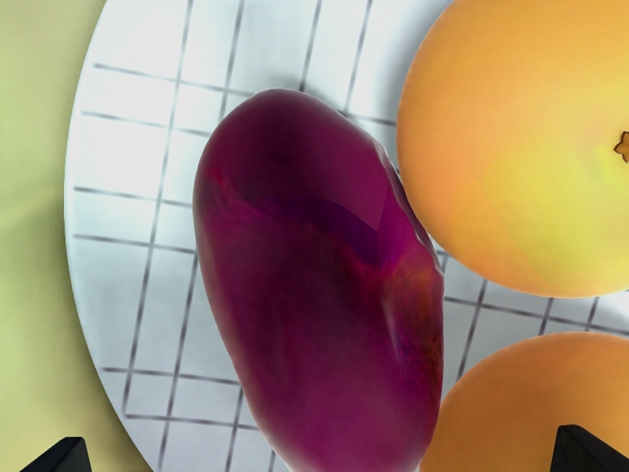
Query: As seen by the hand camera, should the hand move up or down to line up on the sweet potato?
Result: Up.
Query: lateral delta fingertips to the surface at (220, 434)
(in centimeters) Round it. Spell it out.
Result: Three centimetres left.
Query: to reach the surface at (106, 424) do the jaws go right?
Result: Nope.
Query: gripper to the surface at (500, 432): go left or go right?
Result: Right.
